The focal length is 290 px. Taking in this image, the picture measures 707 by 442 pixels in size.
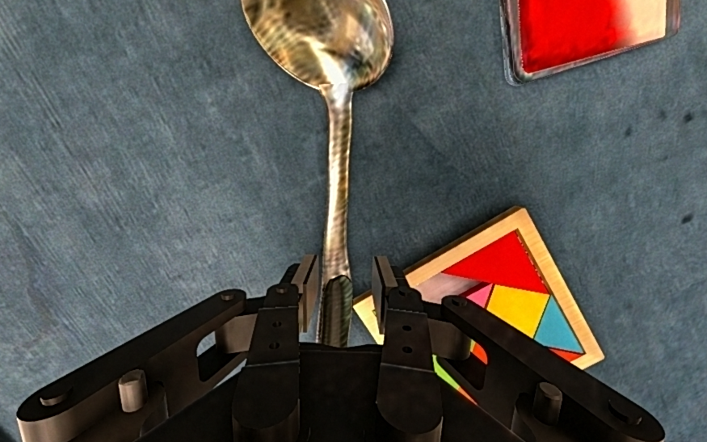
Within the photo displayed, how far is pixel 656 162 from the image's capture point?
17.5 cm

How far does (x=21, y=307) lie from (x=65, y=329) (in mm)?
31

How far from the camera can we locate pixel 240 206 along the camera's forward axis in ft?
0.58

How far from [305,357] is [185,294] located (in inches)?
5.88

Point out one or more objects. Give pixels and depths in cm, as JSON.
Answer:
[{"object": "metal ladle", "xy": [323, 26], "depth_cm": 14.3}]

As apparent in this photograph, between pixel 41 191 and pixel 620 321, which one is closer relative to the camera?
pixel 41 191

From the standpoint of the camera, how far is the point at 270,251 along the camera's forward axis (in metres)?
0.18

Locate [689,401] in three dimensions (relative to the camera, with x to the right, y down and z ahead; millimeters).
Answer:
(230, 123, 212)

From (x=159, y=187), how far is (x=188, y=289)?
0.222 ft

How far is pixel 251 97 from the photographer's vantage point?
16.3 cm

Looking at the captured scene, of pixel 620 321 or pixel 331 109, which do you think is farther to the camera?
pixel 620 321

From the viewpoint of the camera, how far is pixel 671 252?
18.7cm

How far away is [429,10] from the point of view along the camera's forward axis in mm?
155

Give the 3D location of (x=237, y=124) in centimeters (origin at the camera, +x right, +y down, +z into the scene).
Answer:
(-6.8, -5.8, 16.6)

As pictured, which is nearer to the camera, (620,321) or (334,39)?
(334,39)

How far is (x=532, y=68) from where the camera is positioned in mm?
154

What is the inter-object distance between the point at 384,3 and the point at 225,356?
147mm

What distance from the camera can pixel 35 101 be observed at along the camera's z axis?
0.532 feet
